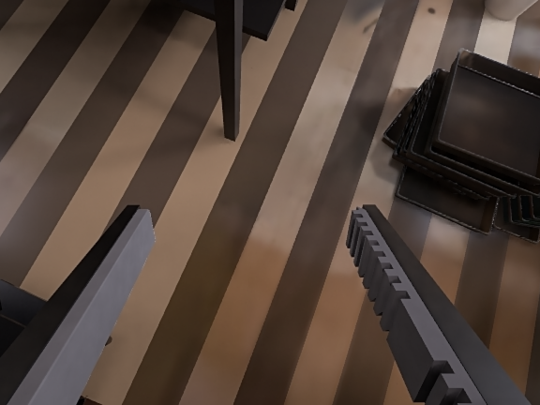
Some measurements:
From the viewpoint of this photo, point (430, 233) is 1040 mm away.
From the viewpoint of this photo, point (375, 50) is 1198 mm away.
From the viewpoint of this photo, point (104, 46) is 1068 mm away.
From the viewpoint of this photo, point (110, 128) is 996 mm away.
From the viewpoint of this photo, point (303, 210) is 1007 mm away.
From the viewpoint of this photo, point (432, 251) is 1025 mm away.
